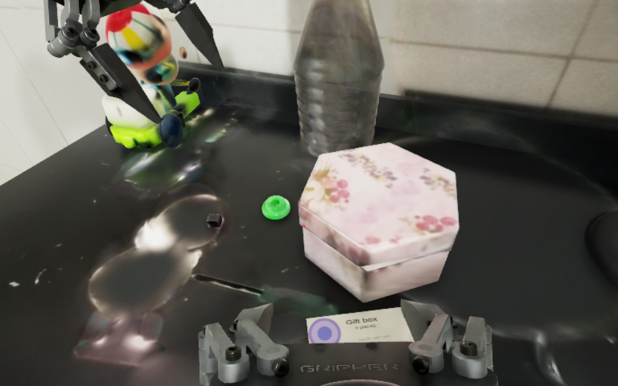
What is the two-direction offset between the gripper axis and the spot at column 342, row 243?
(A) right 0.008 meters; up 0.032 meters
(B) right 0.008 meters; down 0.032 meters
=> (A) right 0.008 meters; up 0.032 meters
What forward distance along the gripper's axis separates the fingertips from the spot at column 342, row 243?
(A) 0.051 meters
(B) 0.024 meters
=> (A) 0.051 meters
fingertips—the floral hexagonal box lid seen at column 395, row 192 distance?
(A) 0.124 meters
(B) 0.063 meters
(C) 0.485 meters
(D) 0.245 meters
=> (A) 0.124 meters
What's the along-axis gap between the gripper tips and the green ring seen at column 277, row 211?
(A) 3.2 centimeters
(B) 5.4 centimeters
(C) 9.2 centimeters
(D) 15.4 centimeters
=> (D) 15.4 centimeters
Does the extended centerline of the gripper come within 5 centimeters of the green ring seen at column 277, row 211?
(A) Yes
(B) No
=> (B) No
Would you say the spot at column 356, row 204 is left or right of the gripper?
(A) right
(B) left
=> (A) right
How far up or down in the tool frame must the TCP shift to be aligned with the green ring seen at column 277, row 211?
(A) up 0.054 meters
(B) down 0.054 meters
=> (A) up 0.054 meters
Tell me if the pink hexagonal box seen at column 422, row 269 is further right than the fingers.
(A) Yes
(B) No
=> (A) Yes
